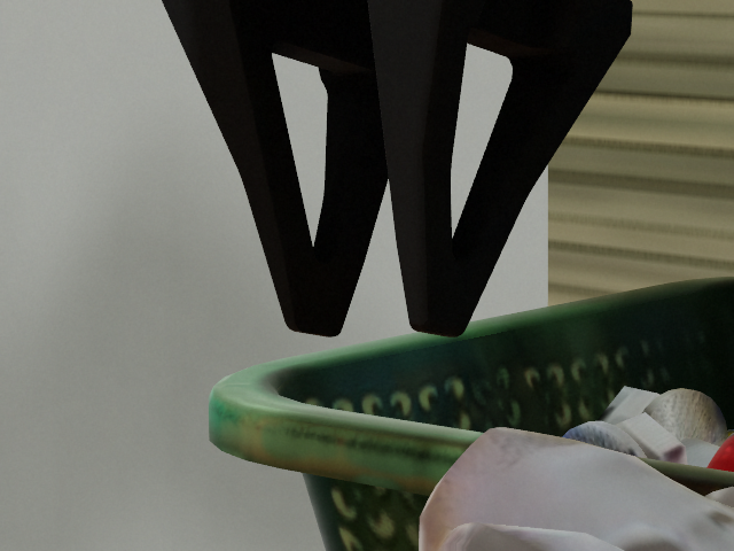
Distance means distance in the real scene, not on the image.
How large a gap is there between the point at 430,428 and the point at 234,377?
7.9cm

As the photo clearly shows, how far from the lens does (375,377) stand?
581 millimetres

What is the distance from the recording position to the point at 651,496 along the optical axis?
30.1cm

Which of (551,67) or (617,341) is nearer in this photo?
(551,67)

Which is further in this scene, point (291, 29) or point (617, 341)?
point (617, 341)

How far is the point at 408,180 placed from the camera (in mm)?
439

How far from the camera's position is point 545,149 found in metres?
0.463

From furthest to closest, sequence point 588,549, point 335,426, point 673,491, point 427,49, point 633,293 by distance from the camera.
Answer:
point 633,293
point 335,426
point 427,49
point 673,491
point 588,549

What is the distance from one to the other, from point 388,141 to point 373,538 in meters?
0.113

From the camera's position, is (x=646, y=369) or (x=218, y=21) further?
(x=646, y=369)

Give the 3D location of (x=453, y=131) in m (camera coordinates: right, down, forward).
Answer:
(0.017, -0.028, 0.440)

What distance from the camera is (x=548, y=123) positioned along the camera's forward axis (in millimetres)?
461

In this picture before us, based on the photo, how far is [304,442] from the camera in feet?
1.619

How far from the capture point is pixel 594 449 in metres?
0.309

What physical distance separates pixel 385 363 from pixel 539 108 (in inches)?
5.47

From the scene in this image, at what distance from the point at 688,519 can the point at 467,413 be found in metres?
0.308

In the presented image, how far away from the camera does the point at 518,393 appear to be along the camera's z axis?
62.4cm

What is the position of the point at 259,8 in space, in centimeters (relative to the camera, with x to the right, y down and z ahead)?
(-2.2, -5.5, 46.3)

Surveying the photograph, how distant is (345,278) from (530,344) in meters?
0.162

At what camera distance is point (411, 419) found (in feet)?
1.931

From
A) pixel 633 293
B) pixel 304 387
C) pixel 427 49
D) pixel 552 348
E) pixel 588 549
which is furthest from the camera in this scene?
pixel 633 293

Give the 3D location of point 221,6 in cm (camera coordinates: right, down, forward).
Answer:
(-2.9, -5.4, 45.7)
